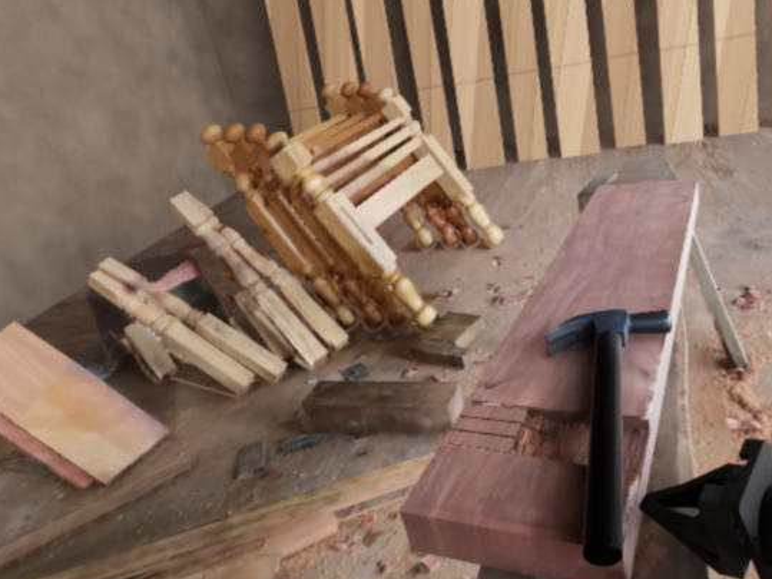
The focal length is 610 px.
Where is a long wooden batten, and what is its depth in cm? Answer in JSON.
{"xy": [145, 562], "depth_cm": 104.9}
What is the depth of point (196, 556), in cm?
107.0
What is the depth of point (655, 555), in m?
0.46
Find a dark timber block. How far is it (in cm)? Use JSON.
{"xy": [440, 399], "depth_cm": 128.7}
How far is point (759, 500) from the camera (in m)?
0.40
